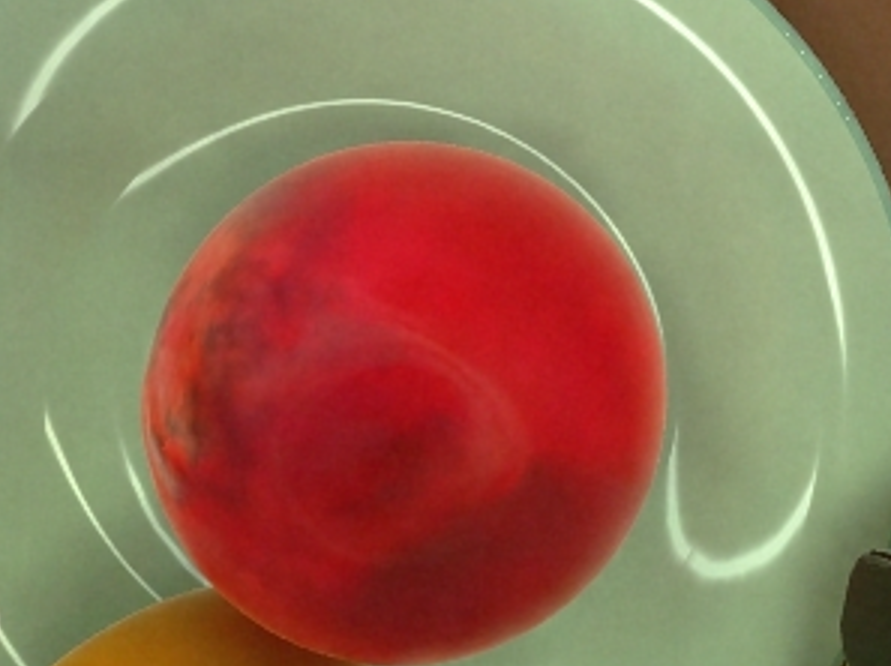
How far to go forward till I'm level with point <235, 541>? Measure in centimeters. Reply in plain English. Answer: The approach depth from the fingertips to point <235, 541> is about 2.6 cm.
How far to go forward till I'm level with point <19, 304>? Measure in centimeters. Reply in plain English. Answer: The approach depth from the fingertips to point <19, 304> is about 8.9 cm.
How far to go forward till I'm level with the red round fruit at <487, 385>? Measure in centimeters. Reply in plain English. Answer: The approach depth from the fingertips to the red round fruit at <487, 385> is about 3.2 cm.
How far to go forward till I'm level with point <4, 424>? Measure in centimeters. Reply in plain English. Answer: The approach depth from the fingertips to point <4, 424> is about 7.9 cm.
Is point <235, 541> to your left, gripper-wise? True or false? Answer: True.
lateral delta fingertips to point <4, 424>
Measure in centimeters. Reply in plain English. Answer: The TCP must translate sideways to align with point <4, 424>, by 7.4 cm to the left.
